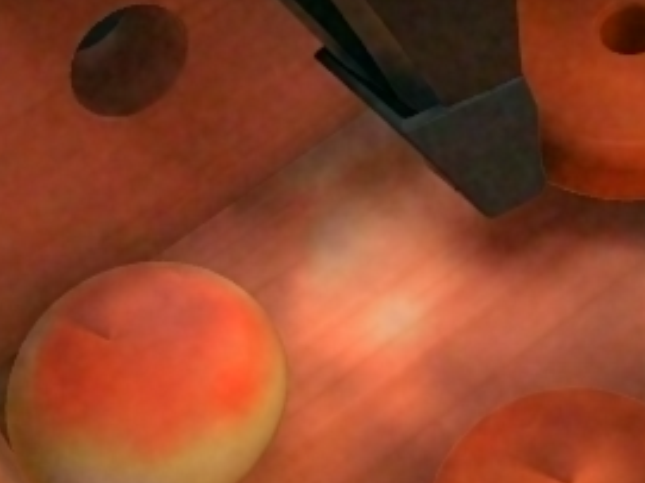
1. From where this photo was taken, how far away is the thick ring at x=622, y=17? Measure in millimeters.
147 millimeters
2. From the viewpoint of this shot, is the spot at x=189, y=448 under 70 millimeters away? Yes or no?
No
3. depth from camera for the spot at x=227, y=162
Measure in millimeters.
172 millimeters
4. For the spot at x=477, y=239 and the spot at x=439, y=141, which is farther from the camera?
The spot at x=477, y=239
